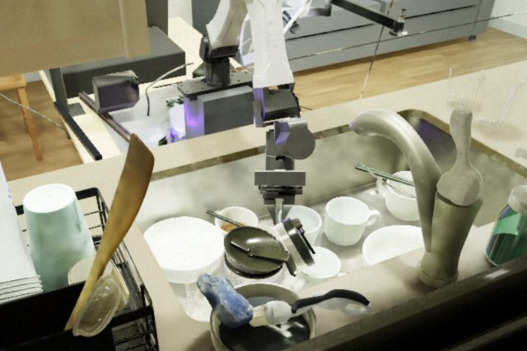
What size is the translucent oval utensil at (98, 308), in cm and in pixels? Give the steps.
Actual size ≈ 6.1 cm
Endpoints: (83, 336), (115, 281)
Apparent size = √((115 − 83)² + (336 − 281)²) = 64 px
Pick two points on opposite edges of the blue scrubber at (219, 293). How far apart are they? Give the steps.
Actual size ≈ 8.0 cm
Endpoints: (201, 274), (246, 323)
Apparent size = √((246 − 201)² + (323 − 274)²) = 67 px
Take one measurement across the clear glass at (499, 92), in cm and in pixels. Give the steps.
Actual size ≈ 13.3 cm
Endpoints: (492, 131), (505, 66)
Apparent size = √((505 − 492)² + (131 − 66)²) = 66 px
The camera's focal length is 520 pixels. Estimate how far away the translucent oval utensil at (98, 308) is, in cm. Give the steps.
Distance from the camera = focal length × actual size / apparent size = 520 × 6.1 / 64 = 49.6 cm
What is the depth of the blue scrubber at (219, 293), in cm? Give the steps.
Distance from the camera = focal length × actual size / apparent size = 520 × 8.0 / 67 = 62.1 cm
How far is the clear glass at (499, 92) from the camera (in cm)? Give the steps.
Distance from the camera = focal length × actual size / apparent size = 520 × 13.3 / 66 = 104.8 cm
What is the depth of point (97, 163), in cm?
102.8
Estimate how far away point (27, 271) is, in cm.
64.4
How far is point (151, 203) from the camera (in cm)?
104.4
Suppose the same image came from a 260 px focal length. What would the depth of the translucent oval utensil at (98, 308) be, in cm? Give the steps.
Distance from the camera = focal length × actual size / apparent size = 260 × 6.1 / 64 = 24.8 cm
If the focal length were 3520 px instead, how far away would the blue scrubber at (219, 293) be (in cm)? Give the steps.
Distance from the camera = focal length × actual size / apparent size = 3520 × 8.0 / 67 = 420.3 cm
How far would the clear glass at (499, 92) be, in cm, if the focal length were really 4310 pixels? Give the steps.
Distance from the camera = focal length × actual size / apparent size = 4310 × 13.3 / 66 = 868.5 cm
